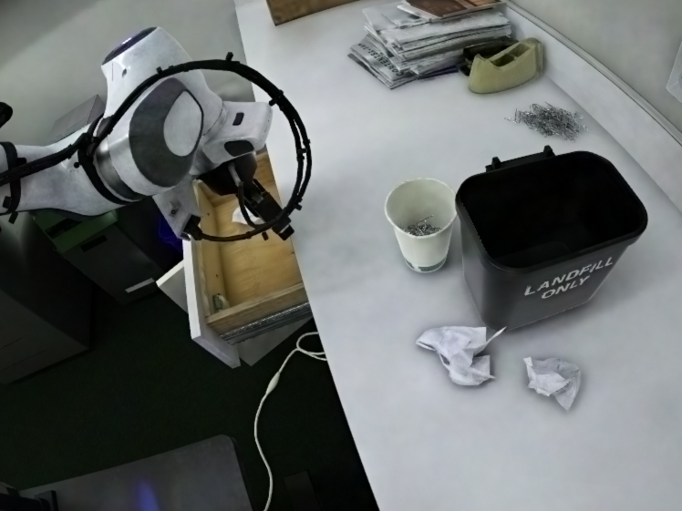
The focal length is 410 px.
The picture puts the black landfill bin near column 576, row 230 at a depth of 18.9 inches.
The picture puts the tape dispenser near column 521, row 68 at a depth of 27.5 inches.
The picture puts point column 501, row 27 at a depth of 29.6 inches.
